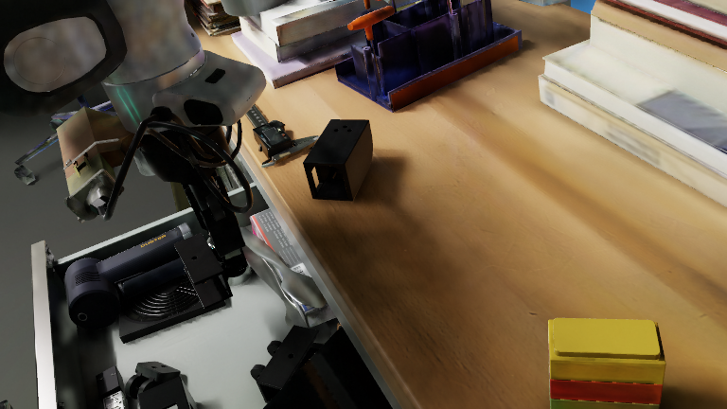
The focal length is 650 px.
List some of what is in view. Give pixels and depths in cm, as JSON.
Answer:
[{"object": "white book", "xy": [688, 125], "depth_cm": 55.4}, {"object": "black bracket", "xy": [204, 263], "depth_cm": 65.3}]

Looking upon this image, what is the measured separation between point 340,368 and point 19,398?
5.031 feet

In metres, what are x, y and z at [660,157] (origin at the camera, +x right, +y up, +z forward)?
(0.270, 0.043, 0.594)

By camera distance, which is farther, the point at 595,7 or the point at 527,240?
the point at 595,7

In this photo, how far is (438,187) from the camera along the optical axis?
0.643m

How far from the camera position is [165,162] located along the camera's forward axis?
0.570 metres

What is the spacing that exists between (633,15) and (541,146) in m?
0.148

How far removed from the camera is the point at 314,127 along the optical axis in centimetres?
78.2

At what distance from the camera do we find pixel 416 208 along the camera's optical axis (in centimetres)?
62.3

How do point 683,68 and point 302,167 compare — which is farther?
point 302,167

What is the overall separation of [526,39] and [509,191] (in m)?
0.335

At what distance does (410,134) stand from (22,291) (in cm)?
191.1

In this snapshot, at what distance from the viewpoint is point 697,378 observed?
0.428 m

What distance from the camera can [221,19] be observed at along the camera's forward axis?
1.073 m

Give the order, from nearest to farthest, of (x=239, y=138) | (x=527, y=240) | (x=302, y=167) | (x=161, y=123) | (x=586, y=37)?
(x=161, y=123) < (x=527, y=240) < (x=239, y=138) < (x=302, y=167) < (x=586, y=37)

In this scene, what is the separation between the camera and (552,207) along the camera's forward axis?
1.931ft

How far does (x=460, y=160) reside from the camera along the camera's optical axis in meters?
0.673

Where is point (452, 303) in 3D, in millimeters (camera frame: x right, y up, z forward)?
(71, -78, 518)
